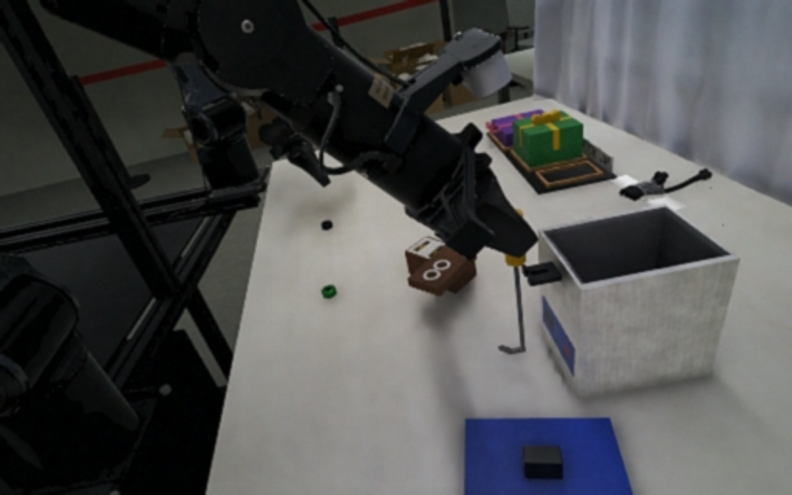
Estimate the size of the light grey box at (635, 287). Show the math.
Actual size ≈ 14.7 cm
Edge pixels: (620, 212), (655, 385)
Apparent size = √((655 - 620)² + (385 - 212)²) = 177 px
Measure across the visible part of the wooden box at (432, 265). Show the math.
Actual size ≈ 8.5 cm
Edge pixels: (405, 256), (471, 278)
Apparent size = √((471 - 405)² + (278 - 256)²) = 70 px
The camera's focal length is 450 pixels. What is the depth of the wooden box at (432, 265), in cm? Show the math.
Depth = focal length × actual size / apparent size = 450 × 8.5 / 70 = 54.6 cm
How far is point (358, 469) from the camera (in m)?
0.363
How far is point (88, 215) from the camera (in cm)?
94.4
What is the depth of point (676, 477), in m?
0.312
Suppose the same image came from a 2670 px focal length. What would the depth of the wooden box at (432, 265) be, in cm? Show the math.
Depth = focal length × actual size / apparent size = 2670 × 8.5 / 70 = 324.2 cm
